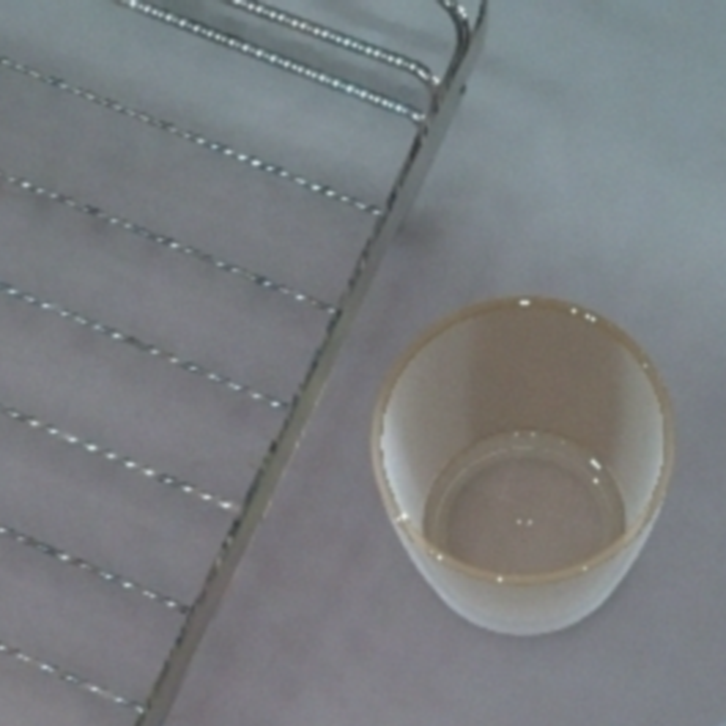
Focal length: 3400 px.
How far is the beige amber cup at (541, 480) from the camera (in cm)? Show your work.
Real size ≈ 8.3 cm
Endpoints: (457, 311), (602, 601)
Size in pixels = √((602 − 457)² + (601 − 311)²) = 324 px
Distance = focal length × real size / size in pixels = 3400 × 8.3 / 324 = 87.1 cm
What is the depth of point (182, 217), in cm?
93.9
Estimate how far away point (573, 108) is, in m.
0.937
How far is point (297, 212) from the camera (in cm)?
93.7
